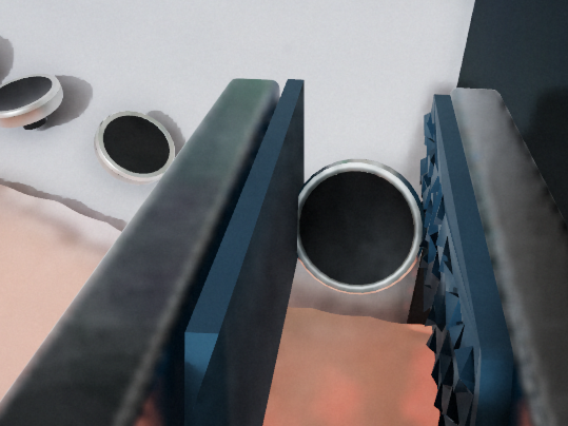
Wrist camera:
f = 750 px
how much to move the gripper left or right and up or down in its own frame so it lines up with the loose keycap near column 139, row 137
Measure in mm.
49mm left and 20mm down
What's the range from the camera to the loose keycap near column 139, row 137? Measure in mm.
158mm
